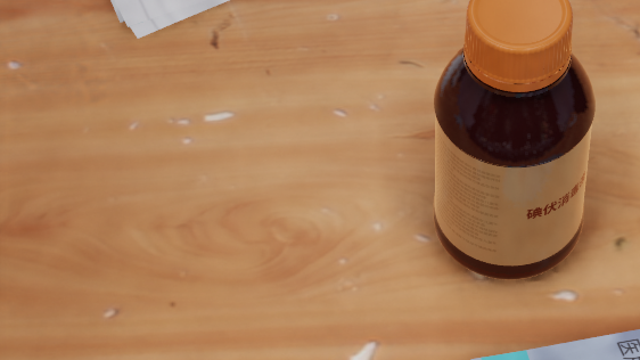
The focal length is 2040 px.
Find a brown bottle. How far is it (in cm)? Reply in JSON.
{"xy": [541, 142], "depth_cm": 55.5}
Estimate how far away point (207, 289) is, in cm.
60.8
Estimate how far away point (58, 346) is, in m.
0.597
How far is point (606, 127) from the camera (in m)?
0.641
